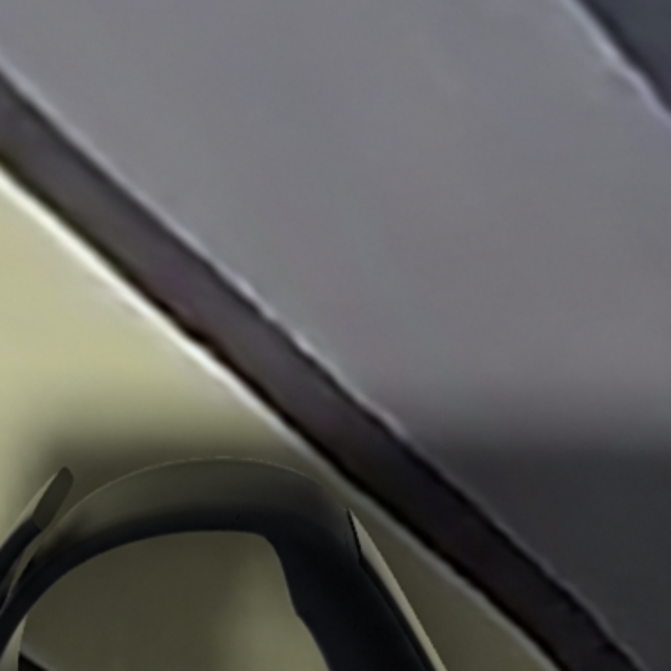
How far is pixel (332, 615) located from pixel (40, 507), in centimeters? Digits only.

3.0

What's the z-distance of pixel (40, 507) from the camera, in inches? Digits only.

2.8

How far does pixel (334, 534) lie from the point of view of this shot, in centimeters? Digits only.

7.3

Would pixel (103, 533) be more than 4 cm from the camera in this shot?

Yep.

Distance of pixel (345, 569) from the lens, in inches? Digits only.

2.8

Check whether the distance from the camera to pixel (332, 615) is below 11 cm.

Yep.

